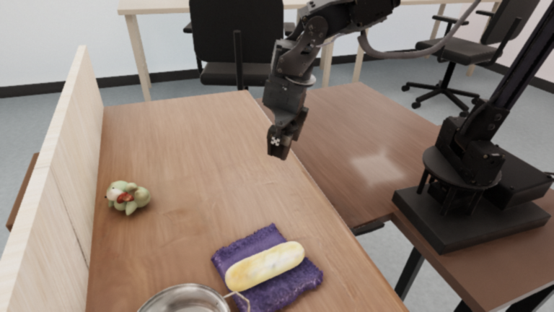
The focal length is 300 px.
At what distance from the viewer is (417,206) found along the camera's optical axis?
484mm

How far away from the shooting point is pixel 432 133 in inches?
28.58

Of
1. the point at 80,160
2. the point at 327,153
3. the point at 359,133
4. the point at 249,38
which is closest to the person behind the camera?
the point at 80,160

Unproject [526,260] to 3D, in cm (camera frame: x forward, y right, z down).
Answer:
(43.8, 36.1, 15.1)

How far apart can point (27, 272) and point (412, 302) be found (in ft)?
3.980

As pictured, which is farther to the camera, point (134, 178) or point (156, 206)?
point (134, 178)

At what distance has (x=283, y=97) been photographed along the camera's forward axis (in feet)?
1.218

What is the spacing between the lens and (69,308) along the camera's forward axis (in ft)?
0.980

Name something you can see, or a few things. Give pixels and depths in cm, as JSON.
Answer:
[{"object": "bread", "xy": [267, 261], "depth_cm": 35.6}, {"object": "light green toy", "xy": [125, 199], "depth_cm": 44.2}]

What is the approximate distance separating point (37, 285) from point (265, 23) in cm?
140.2

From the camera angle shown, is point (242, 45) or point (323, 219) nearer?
point (323, 219)

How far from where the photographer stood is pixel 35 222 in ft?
0.879

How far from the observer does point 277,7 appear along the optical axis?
1386 mm

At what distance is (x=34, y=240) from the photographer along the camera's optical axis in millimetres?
259

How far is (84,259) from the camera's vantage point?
372mm

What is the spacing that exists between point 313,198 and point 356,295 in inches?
6.75

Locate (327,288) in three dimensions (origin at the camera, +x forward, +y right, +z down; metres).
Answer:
(0.369, 0.061, 0.162)

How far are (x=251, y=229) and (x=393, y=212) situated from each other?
0.243 meters
